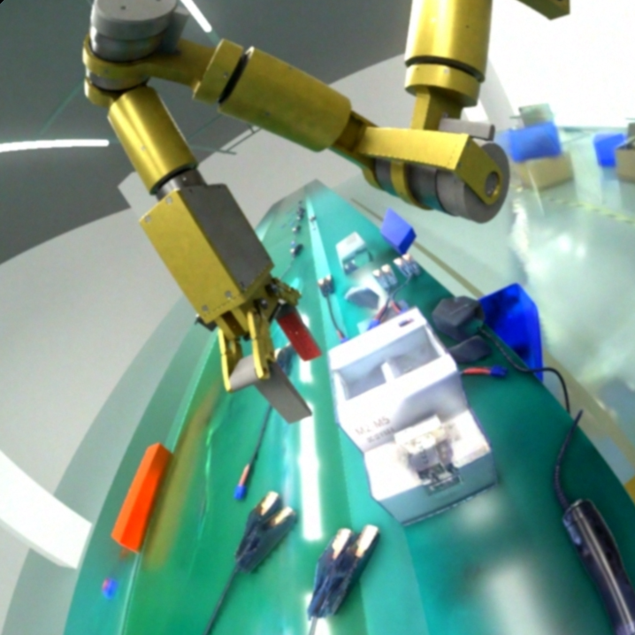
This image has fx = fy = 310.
**Work out how far pixel x=500, y=166 is from the blue block at pixel x=399, y=240.
[a] 16.0 inches
[b] 28.5 inches**
[b] 28.5 inches

**how far the dark blue cable connector at pixel x=340, y=551 from pixel x=485, y=485
[a] 7.4 inches
[b] 15.6 inches**
[a] 7.4 inches

**depth from camera for the dark blue cable connector at pixel x=340, y=551
[a] 6.9 inches
[b] 11.9 inches**
[b] 11.9 inches

**what is distance of the blue block at pixel x=399, y=240 to the camera
[a] 55.1 inches
[b] 83.4 inches
[c] 36.5 inches**
[c] 36.5 inches

**Camera-to-pixel x=500, y=166 range?
[a] 8.6 inches
[b] 3.0 inches
[c] 14.5 inches
[d] 5.1 inches**
[a] 8.6 inches

**depth check: pixel x=168, y=205 vs pixel x=374, y=126, which is farther
[a] pixel x=374, y=126
[b] pixel x=168, y=205**
[a] pixel x=374, y=126

**Give the depth of pixel x=340, y=359 relative to the camera.
[a] 4.8 inches
[b] 14.5 inches
[c] 6.9 inches
[d] 10.0 inches**
[b] 14.5 inches

